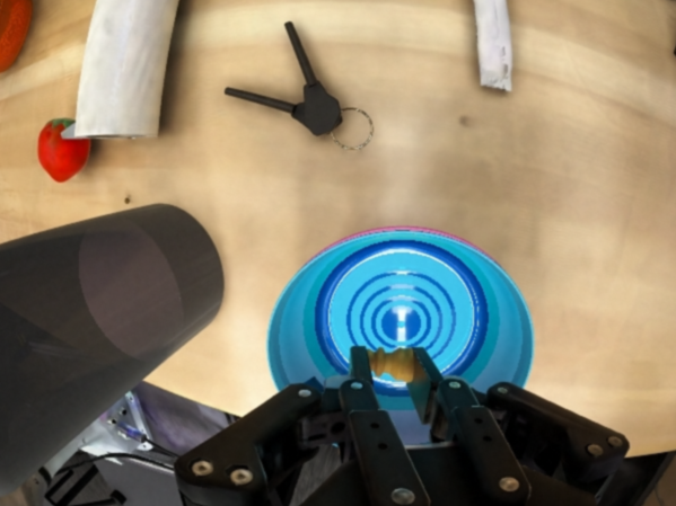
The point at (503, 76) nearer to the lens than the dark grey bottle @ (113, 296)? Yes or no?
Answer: No
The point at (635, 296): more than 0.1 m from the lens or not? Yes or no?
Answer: Yes
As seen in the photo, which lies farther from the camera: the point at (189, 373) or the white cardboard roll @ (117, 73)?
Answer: Farther: the point at (189, 373)
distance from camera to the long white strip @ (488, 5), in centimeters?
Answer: I'd estimate 12.6 cm.
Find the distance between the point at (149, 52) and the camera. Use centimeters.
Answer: 14.3 cm or so.
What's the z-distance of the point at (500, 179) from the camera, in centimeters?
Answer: About 16.1 cm.
